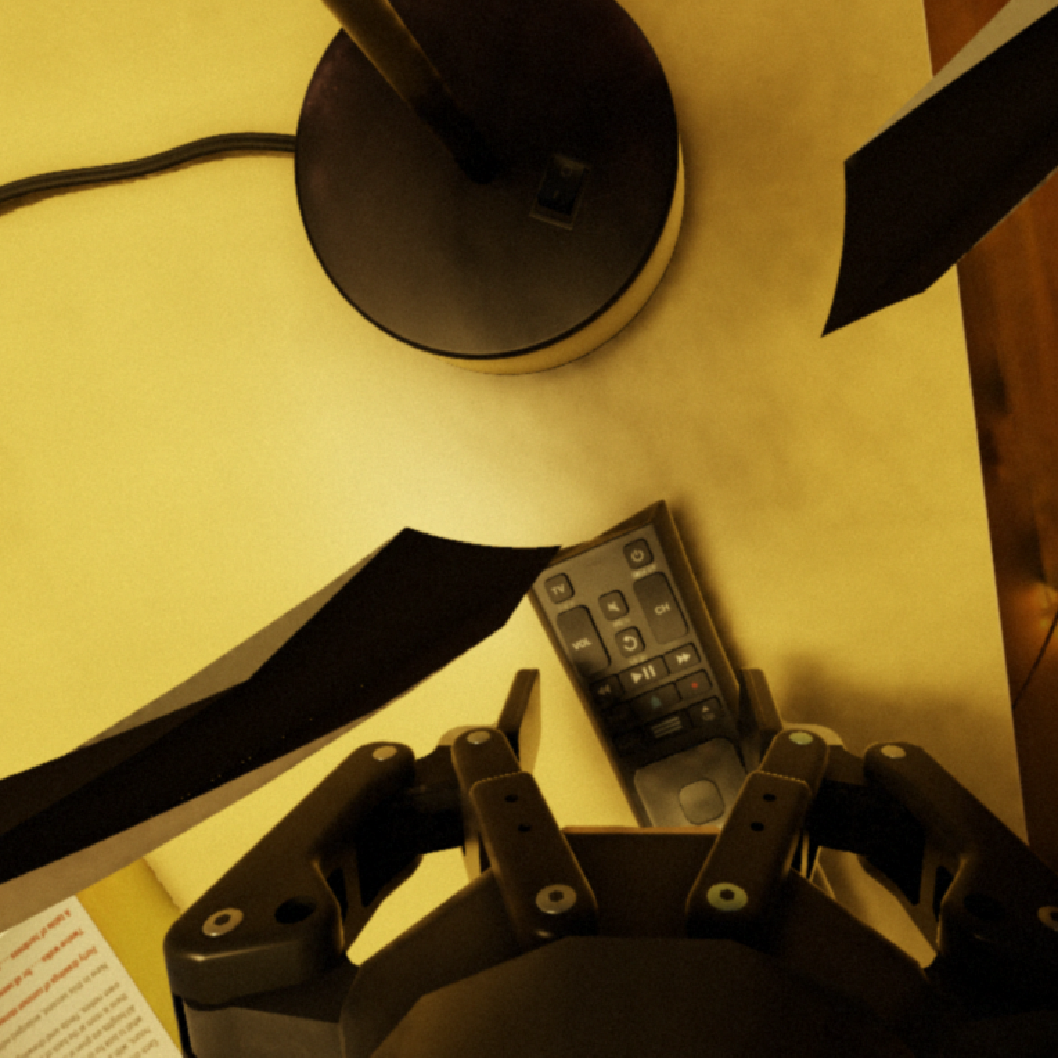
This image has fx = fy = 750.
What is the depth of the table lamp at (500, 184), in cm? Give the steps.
Real size ~ 11.9 cm
Endpoints: (294, 184), (685, 184)
Size in the image = 685 - 294 = 391 px
Depth = focal length * real size / size in the image = 750 * 11.9 / 391 = 22.8 cm
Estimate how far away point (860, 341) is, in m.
0.241
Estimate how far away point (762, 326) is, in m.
0.244
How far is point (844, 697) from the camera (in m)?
0.248
